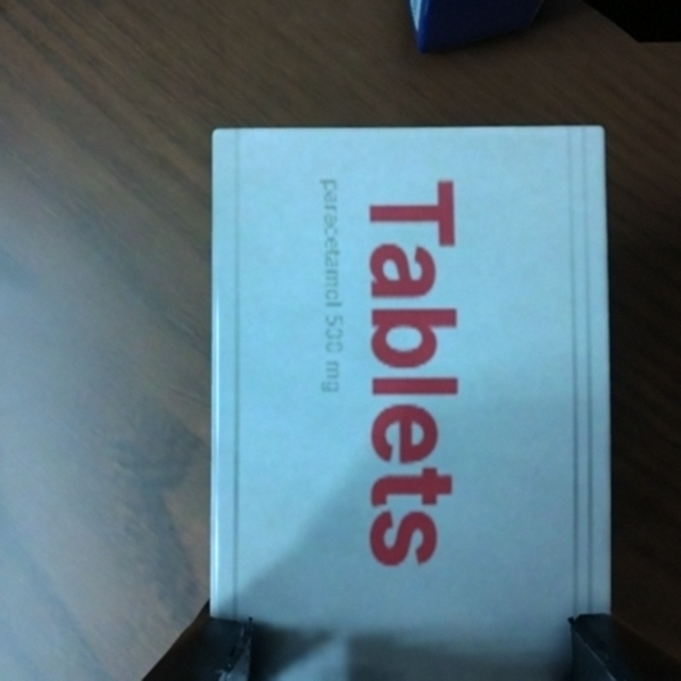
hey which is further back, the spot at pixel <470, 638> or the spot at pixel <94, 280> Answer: spot at pixel <94, 280>
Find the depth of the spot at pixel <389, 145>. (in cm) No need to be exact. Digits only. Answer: 9
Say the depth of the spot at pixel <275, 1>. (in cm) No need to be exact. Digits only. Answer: 17
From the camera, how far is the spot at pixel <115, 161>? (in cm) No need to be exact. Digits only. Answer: 17
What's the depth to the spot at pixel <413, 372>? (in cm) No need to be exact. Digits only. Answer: 9
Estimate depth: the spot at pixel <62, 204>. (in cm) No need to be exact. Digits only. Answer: 17
